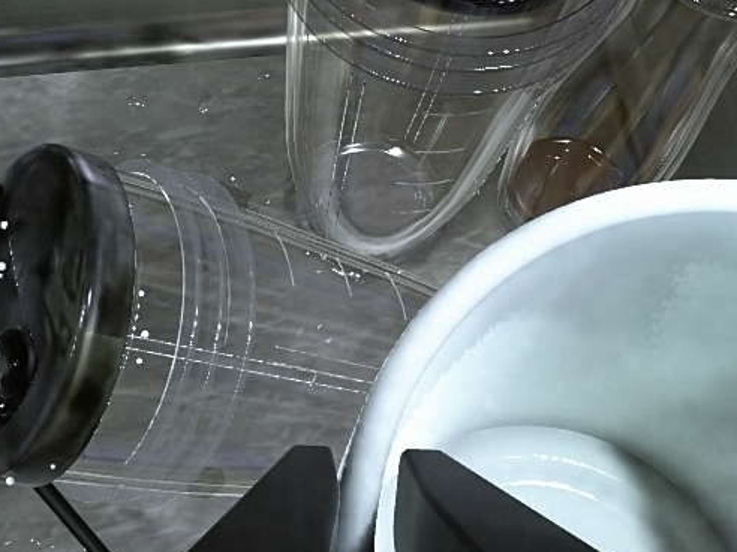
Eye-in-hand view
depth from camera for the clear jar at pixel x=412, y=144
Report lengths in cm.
About 33.0 centimetres
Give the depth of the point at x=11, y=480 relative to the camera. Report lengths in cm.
About 25.1 centimetres
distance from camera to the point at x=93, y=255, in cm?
About 24.1 centimetres
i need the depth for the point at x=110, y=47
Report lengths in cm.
About 45.1 centimetres
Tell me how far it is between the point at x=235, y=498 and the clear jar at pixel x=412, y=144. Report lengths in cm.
About 15.6 centimetres
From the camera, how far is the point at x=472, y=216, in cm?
About 46.0 centimetres
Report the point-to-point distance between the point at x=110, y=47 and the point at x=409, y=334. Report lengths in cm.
About 38.1 centimetres
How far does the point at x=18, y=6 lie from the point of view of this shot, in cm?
About 42.3 centimetres
